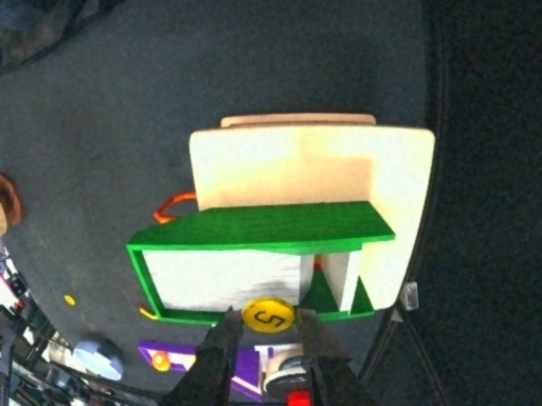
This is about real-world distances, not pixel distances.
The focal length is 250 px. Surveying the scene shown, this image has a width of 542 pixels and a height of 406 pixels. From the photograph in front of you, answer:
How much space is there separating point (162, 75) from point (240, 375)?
0.426 meters

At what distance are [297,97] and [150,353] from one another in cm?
51.5

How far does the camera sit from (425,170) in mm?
137

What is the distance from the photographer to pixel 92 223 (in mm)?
277

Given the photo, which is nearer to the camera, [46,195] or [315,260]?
[315,260]

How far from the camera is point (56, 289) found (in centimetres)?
34.0

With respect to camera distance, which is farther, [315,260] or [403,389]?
[403,389]

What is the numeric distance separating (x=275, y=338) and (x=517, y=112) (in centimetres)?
42.7

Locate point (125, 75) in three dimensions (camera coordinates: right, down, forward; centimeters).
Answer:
(-15.0, -13.2, 20.4)

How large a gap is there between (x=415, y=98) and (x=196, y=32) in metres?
0.230

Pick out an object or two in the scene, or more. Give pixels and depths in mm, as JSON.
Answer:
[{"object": "cooking pot", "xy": [281, 368], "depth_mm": 332}, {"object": "dark pot lid", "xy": [299, 380], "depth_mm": 312}, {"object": "chute", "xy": [177, 277], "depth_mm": 129}, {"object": "coin", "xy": [258, 319], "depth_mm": 110}, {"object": "bowl", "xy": [104, 353], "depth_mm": 360}]

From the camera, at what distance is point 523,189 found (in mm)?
121

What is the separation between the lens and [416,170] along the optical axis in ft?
0.450

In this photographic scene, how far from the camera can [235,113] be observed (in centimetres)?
22.6

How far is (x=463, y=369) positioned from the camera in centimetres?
16.7

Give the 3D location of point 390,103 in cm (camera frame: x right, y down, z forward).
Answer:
(12.1, -10.2, 22.0)

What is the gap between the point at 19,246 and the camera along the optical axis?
30.1 centimetres

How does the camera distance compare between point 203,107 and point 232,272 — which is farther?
point 203,107
